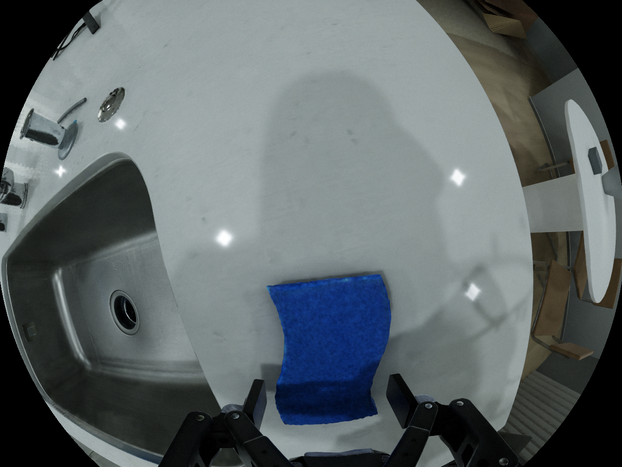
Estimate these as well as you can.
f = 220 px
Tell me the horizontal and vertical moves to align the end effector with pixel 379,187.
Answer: Right by 3.6 cm, up by 13.9 cm.
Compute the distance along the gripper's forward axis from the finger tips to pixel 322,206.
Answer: 0.6 cm.
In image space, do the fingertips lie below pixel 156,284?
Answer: Yes.
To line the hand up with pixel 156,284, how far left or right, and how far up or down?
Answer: Left by 33.9 cm, up by 0.8 cm.
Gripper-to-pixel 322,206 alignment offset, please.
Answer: Left by 0.4 cm, up by 12.4 cm.
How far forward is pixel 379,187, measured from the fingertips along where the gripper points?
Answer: 0.7 cm.
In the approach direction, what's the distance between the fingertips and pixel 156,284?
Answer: 23.9 cm.
